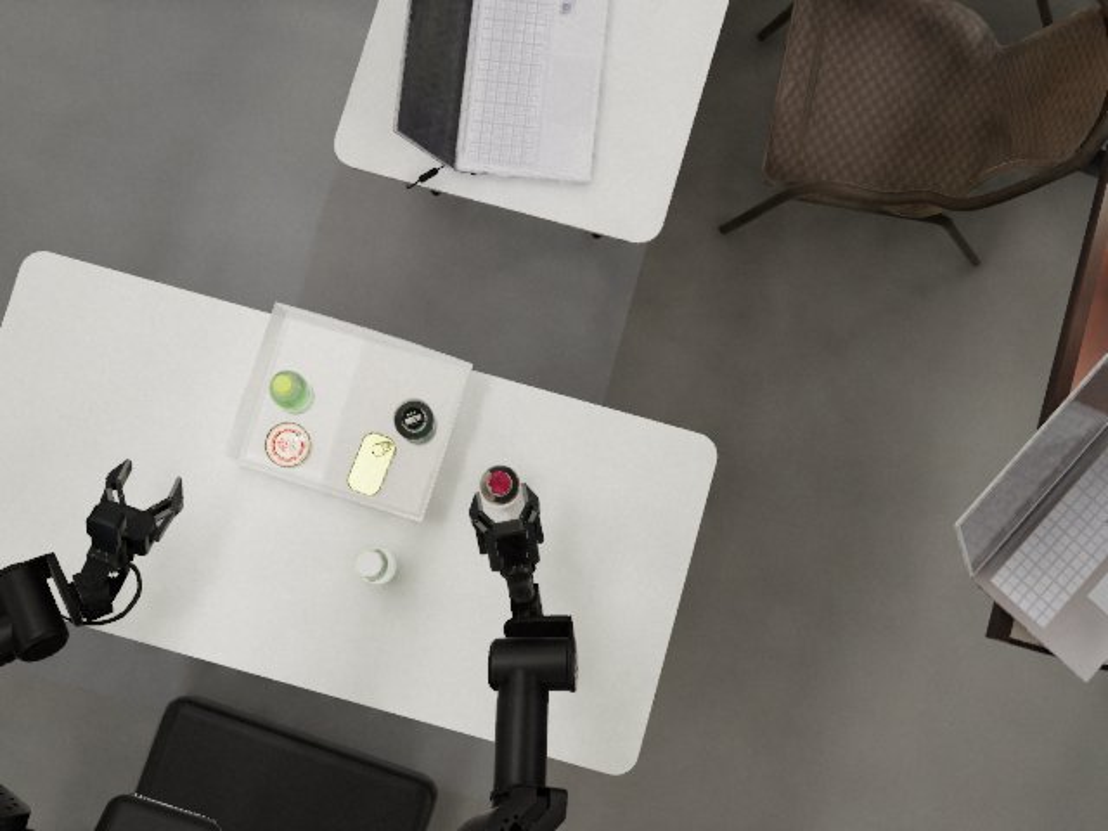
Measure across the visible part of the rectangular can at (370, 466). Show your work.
Actual size ≈ 10.2 cm
Edges: (360, 493), (383, 434)
Size in pixels = √((383 - 360)² + (493 - 434)²) = 63 px
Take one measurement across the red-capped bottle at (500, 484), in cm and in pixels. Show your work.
Actual size ≈ 6.9 cm
Edges: (500, 463), (500, 507)
Size in pixels = 507 - 463 = 44 px
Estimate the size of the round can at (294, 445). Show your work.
Actual size ≈ 7.8 cm
Edges: (265, 445), (313, 445)
Size in pixels = 313 - 265 = 48 px
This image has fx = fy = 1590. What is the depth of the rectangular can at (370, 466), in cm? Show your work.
Distance = focal length · actual size / size in pixels = 1590 · 10.2 / 63 = 257.4 cm
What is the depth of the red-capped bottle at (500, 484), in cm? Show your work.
Distance = focal length · actual size / size in pixels = 1590 · 6.9 / 44 = 249.3 cm
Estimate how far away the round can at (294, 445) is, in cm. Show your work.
Distance = focal length · actual size / size in pixels = 1590 · 7.8 / 48 = 258.4 cm
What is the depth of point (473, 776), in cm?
333.9
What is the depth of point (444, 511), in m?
2.61
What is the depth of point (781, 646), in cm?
337.8
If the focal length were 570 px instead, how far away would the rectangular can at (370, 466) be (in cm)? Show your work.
Distance = focal length · actual size / size in pixels = 570 · 10.2 / 63 = 92.3 cm
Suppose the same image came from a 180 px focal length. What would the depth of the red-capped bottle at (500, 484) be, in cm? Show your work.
Distance = focal length · actual size / size in pixels = 180 · 6.9 / 44 = 28.2 cm
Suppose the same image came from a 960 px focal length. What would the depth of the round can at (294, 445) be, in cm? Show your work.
Distance = focal length · actual size / size in pixels = 960 · 7.8 / 48 = 156.0 cm
